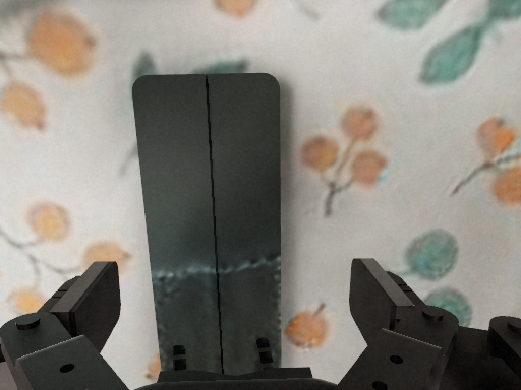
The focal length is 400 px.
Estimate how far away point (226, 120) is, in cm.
17.3
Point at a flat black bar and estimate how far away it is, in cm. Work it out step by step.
Pixel: (231, 279)
Endpoints: (145, 225), (280, 223)
Size in the image = √((280 - 145)² + (225 - 223)²) = 135 px
True size ≈ 6.2 cm
Depth = focal length × true size / size in the image = 400 × 6.2 / 135 = 18.4 cm
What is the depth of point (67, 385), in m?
0.07
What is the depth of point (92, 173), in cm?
18.8
